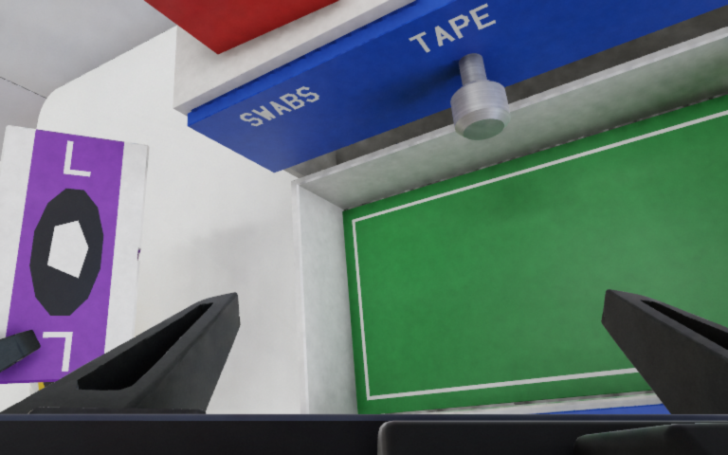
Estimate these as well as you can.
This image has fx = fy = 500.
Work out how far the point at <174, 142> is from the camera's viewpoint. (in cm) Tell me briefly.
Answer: Roughly 47.3 centimetres from the viewpoint.
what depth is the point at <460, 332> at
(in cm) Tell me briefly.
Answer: 26.9 centimetres, roughly.
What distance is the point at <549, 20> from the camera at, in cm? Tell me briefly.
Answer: About 19.2 centimetres from the camera.
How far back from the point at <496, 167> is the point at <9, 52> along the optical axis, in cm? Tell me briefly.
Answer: 28.1 centimetres more distance.
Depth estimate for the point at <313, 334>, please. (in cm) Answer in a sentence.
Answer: I'd estimate 27.0 centimetres.
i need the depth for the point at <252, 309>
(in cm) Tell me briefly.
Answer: Roughly 37.2 centimetres from the viewpoint.
